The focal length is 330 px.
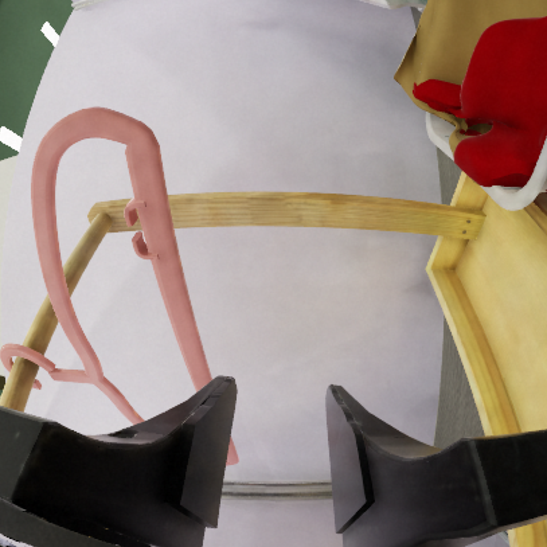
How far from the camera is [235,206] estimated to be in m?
0.430

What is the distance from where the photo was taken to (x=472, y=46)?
12.19 inches

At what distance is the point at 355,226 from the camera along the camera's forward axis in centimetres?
44.7

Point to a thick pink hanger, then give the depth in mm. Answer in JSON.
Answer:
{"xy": [163, 241], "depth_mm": 167}

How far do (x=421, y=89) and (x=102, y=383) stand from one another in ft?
1.648

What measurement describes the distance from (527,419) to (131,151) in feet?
1.519

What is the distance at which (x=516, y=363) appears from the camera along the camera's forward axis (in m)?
0.329

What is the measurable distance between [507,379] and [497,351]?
4.5 centimetres

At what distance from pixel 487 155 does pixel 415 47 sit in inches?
9.35

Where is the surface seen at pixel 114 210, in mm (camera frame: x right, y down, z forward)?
(-223, -94, 427)

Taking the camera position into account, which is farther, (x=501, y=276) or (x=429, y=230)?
(x=429, y=230)

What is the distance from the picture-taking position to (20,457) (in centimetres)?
2.8

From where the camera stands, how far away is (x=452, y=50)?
0.327 meters

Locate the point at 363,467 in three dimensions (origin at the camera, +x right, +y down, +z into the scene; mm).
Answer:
(23, 49, 72)

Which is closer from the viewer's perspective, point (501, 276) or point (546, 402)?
point (546, 402)

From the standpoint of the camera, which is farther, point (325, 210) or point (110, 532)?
point (325, 210)

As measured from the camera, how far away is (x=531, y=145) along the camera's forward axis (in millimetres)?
229

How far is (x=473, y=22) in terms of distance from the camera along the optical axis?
0.944ft
